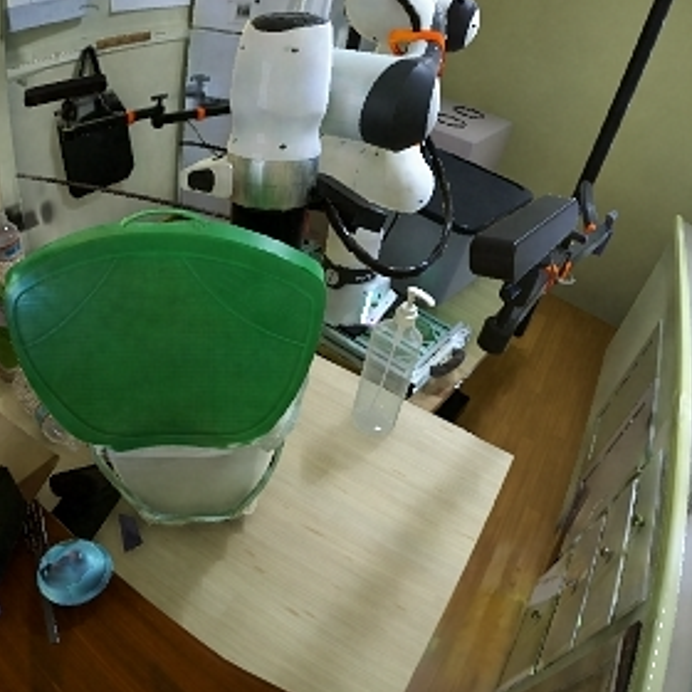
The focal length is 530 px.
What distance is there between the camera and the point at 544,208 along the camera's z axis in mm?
409

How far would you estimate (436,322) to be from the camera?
124.9cm

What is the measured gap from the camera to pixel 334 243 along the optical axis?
106.3 centimetres

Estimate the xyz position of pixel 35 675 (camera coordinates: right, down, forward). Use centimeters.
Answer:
(-30.0, 28.6, 36.9)

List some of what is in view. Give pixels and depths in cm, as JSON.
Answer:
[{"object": "bin", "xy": [134, 376], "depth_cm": 43.8}, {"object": "kitchen drawer", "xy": [633, 589], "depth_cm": 83.0}]

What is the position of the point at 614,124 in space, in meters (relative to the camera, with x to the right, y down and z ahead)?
(0.529, -0.478, 0.943)

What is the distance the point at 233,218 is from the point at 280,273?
11.9cm

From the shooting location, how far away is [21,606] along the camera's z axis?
0.416 metres

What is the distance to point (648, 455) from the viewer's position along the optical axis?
117.6 centimetres

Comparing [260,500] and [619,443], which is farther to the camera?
[619,443]

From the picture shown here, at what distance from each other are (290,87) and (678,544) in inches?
35.08

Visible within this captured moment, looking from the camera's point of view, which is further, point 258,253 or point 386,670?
point 386,670

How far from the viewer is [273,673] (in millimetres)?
532

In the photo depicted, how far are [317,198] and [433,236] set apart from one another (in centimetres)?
75.1

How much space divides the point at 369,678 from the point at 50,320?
0.516 meters

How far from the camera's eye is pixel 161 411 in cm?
46.0

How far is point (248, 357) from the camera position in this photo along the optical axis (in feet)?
1.478

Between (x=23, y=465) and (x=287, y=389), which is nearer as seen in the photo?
(x=287, y=389)
